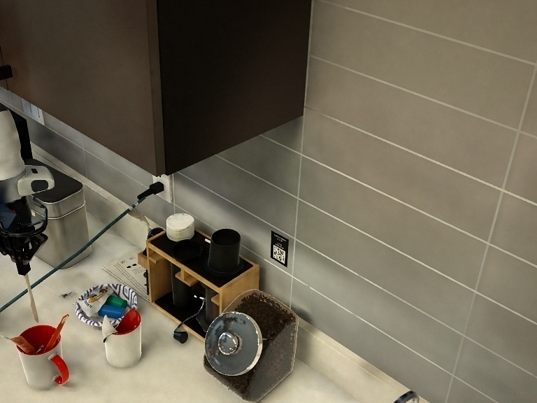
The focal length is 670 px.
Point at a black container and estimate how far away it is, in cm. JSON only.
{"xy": [215, 264], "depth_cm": 148.7}
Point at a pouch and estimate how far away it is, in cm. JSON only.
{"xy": [96, 298], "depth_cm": 163.9}
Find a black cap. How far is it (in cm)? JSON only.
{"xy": [184, 249], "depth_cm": 156.4}
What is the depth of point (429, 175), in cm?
113.2
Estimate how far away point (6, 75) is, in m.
1.26
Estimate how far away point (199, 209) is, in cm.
164.9
